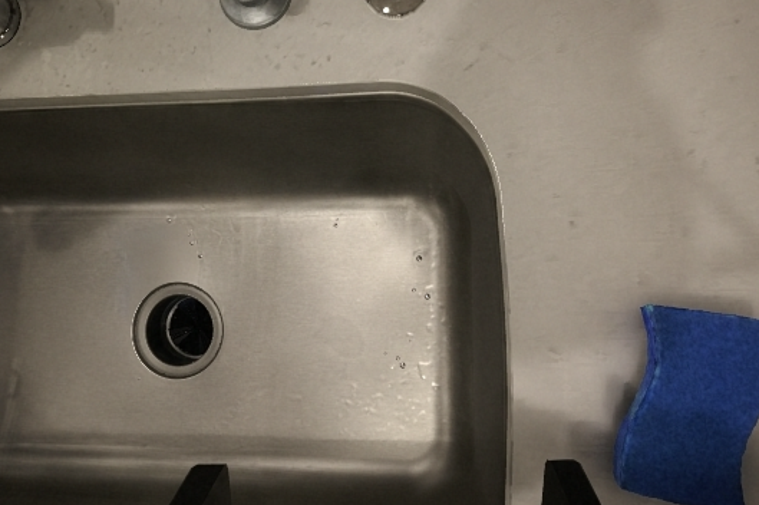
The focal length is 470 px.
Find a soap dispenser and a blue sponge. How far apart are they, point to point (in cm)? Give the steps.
Soap dispenser: pixel (270, 3), depth: about 32.4 cm
Blue sponge: pixel (705, 428), depth: about 26.6 cm
Gap across the image: about 37.9 cm
Depth gap = 32.4 - 26.6 = 5.8 cm
Distance = sqrt(gap across the image^2 + depth gap^2) = sqrt(37.9^2 + 5.8^2) = 38.3 cm
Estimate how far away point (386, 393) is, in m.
0.548
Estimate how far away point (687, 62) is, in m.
0.303
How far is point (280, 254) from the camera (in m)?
0.569
